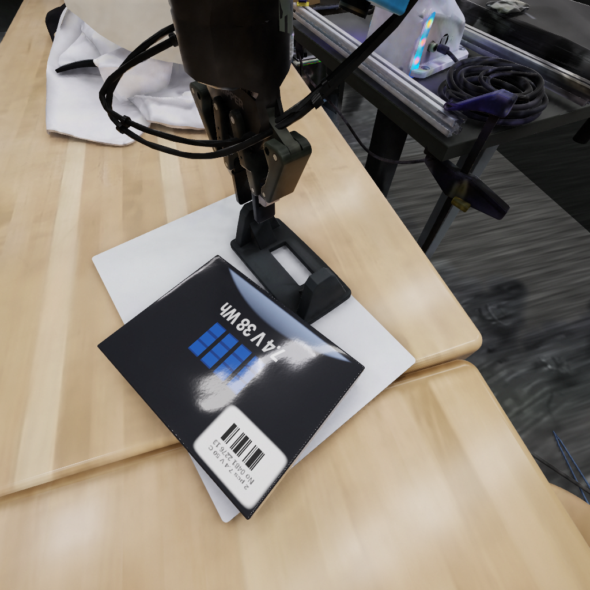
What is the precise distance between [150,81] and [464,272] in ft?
5.275

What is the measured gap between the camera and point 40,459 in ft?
0.779

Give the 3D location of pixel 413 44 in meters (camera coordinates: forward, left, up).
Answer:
(0.551, -0.215, 0.453)

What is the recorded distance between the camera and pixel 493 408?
0.264 metres

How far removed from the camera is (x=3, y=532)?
0.213m

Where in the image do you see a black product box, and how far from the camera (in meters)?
(257,400), 0.222 meters

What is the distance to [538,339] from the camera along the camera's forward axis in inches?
55.26

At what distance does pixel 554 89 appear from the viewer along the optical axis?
53.4cm

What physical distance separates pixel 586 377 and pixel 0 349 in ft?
6.109

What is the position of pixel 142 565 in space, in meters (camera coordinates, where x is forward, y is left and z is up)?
(0.205, 0.103, -0.182)

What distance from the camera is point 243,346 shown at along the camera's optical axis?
24.5 cm

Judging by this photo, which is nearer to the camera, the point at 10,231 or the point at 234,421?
the point at 234,421

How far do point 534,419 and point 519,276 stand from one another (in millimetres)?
747

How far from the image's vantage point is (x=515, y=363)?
4.390ft

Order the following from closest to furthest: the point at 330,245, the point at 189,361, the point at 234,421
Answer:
the point at 234,421 < the point at 189,361 < the point at 330,245

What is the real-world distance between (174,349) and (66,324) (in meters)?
0.144

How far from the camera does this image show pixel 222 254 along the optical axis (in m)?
0.346

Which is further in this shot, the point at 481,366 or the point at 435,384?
the point at 481,366
